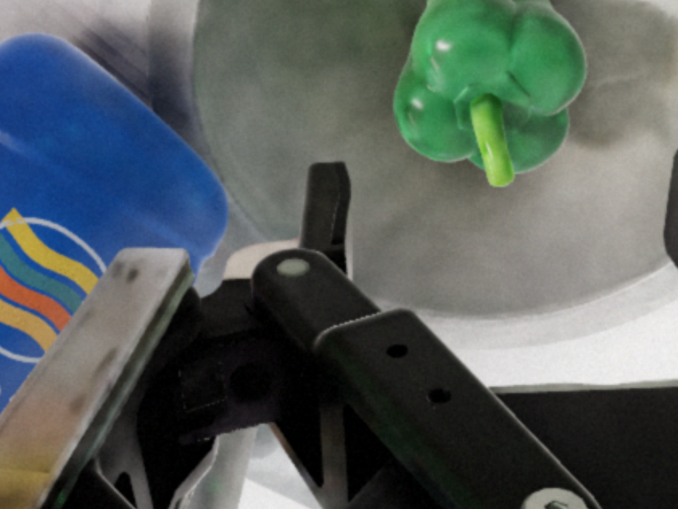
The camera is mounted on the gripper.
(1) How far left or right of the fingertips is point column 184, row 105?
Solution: 7.1 cm to the left
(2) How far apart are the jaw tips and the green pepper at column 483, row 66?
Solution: about 4.8 cm
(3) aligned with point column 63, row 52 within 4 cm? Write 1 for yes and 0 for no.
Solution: 0
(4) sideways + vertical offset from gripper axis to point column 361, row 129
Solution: 2.5 cm to the left and 2.7 cm down
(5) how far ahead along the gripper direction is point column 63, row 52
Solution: about 3.1 cm
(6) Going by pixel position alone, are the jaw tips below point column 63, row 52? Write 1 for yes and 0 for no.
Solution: 1
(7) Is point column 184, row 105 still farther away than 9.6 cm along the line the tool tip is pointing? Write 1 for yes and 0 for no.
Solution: 0
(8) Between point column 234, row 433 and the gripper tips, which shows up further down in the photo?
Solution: point column 234, row 433
